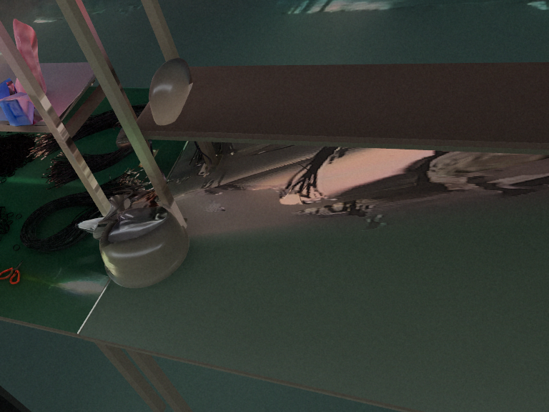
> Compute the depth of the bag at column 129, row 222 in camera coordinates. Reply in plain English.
It's about 1.83 m away.
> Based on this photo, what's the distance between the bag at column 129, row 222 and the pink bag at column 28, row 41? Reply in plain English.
About 0.60 m.
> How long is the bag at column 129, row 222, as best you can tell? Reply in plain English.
About 0.18 m.
